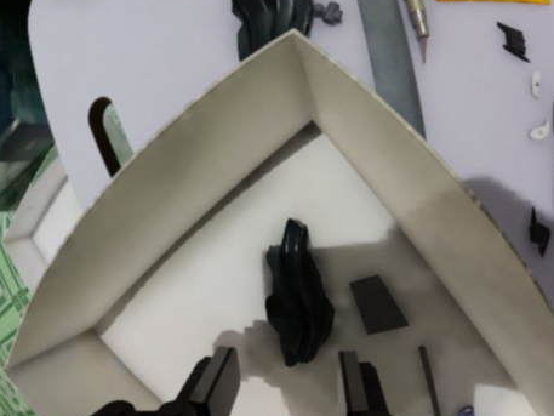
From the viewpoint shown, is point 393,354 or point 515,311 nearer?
point 515,311

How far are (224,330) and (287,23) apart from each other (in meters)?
0.16

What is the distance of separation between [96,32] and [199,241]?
142 millimetres

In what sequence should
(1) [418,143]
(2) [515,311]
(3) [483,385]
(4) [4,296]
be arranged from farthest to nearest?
(4) [4,296] → (3) [483,385] → (2) [515,311] → (1) [418,143]

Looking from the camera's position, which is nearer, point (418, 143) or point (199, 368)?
point (418, 143)

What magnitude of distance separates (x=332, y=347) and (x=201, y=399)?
8.8 cm

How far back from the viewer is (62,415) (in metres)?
0.11

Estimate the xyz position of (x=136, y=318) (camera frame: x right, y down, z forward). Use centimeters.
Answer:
(-8.6, 6.6, 16.9)

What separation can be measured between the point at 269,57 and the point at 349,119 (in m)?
0.03

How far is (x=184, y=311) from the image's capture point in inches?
6.41

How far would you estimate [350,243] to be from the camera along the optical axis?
0.473ft

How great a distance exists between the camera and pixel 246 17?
12.5cm

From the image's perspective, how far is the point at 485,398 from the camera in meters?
0.15

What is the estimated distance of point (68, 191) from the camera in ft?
1.52

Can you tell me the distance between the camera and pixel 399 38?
4.90 inches

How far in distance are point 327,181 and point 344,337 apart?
82 mm

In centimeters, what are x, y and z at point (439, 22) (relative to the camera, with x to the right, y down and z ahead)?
(7.9, -9.4, 12.2)

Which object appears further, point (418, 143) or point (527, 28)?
point (527, 28)

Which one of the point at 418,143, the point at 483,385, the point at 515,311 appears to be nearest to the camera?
the point at 418,143

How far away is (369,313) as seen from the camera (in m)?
0.14

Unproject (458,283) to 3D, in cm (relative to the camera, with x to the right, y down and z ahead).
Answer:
(8.0, 3.4, 12.0)

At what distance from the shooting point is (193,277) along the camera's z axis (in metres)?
0.16

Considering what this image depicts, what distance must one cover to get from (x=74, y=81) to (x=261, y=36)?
0.12m
